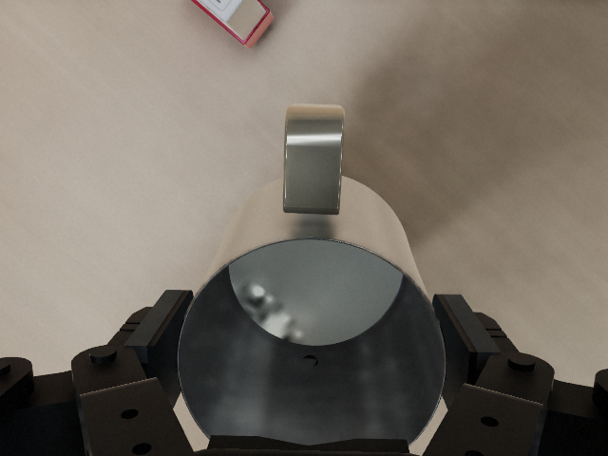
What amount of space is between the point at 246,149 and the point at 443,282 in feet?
0.385

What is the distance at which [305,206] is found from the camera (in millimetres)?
131

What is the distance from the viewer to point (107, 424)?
0.254ft

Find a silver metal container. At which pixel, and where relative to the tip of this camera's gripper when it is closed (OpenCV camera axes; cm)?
[315, 260], offset (0.2, -1.5, 5.4)

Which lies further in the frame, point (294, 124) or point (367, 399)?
point (367, 399)

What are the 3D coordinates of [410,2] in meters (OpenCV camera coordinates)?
(0.047, -0.100, 0.241)

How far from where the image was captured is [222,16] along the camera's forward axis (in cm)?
18.3

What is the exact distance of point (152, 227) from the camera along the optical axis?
268mm

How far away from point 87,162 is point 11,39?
0.209 ft

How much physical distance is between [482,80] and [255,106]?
10.5cm

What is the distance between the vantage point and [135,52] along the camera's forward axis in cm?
24.9

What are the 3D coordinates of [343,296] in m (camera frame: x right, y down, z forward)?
(0.015, 0.026, 0.209)

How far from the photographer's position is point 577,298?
10.71 inches

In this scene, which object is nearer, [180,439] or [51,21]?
[180,439]

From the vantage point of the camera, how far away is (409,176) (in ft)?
0.851

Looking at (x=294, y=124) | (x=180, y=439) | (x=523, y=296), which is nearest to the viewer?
(x=180, y=439)

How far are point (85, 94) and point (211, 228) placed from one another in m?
0.086

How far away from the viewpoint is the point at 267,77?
0.250 metres
